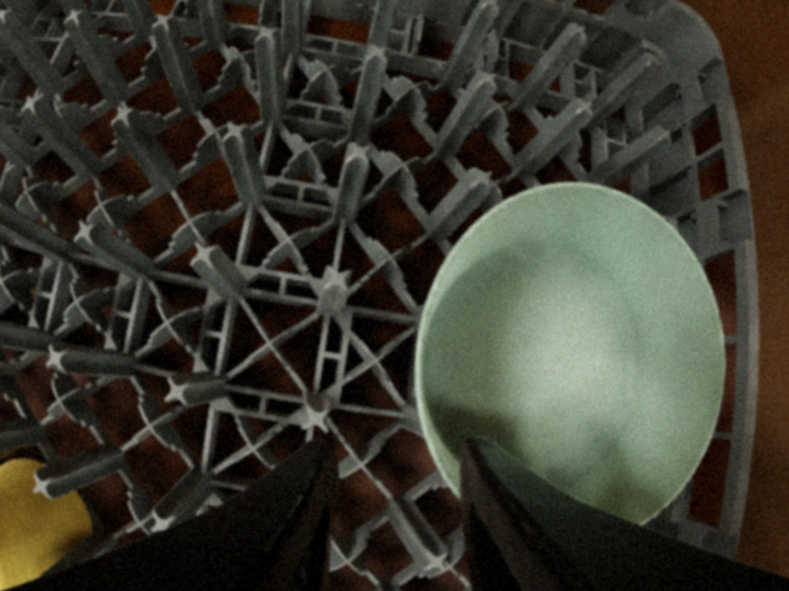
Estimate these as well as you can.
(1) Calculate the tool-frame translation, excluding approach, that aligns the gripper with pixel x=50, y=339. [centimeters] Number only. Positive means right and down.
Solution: (-19, 4)
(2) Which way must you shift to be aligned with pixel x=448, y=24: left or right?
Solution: right
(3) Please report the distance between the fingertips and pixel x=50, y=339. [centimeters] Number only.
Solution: 23
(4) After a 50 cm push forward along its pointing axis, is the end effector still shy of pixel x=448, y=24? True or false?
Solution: False.
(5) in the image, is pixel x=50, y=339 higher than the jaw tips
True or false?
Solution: True.
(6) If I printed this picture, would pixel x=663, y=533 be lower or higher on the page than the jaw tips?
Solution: Lower.
